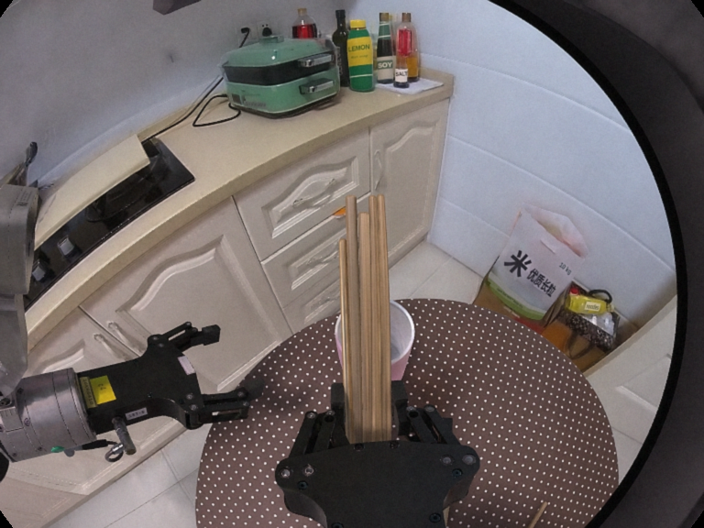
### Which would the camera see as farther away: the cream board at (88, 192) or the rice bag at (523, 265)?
The rice bag.

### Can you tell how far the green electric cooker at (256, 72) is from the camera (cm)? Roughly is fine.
Roughly 63 cm.

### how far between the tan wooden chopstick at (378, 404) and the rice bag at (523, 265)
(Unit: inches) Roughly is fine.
Roughly 36 in.

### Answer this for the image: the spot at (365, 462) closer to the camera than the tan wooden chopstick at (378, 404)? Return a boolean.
True

